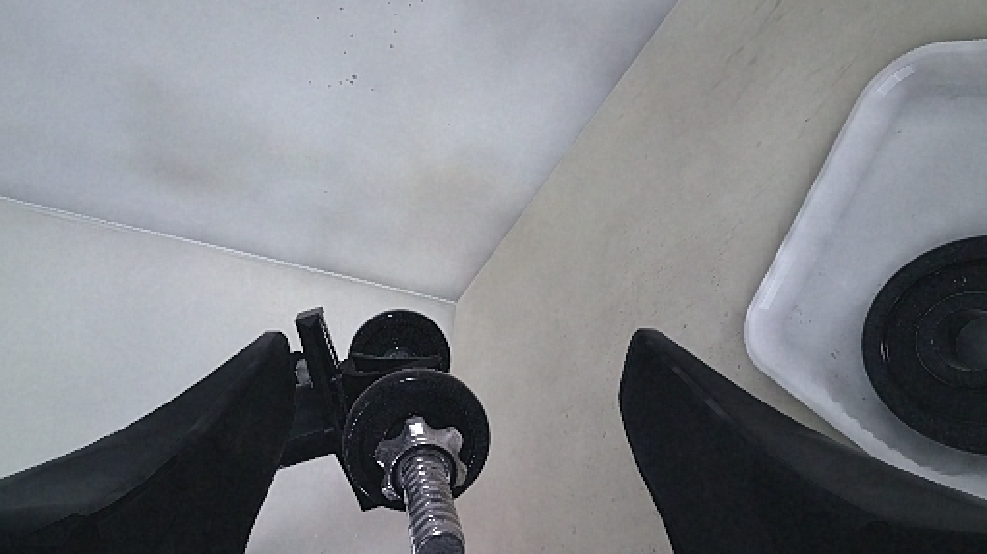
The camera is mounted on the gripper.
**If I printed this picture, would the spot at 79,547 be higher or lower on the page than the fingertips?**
Lower

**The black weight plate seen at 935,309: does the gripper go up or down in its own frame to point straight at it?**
down

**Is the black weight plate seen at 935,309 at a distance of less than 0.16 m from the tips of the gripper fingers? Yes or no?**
No

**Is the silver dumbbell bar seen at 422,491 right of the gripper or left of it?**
left

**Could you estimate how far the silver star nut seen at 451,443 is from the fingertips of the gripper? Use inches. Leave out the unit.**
7.4

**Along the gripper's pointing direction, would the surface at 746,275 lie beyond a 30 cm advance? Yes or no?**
No

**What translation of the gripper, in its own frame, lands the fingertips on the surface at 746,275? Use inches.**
right: 8.4, down: 3.5, forward: 9.6

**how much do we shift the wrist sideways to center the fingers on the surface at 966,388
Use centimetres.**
right: 21.8

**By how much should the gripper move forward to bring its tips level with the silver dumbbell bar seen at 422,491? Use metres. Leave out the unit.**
0.083

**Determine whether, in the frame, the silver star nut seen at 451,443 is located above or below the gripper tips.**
Below

